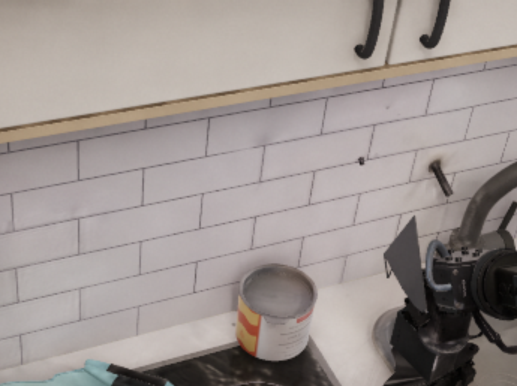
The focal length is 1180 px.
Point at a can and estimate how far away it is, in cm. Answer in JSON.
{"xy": [261, 305], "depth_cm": 98.8}
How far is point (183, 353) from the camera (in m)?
1.003
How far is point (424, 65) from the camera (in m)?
0.858
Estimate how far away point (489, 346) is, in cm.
116.7
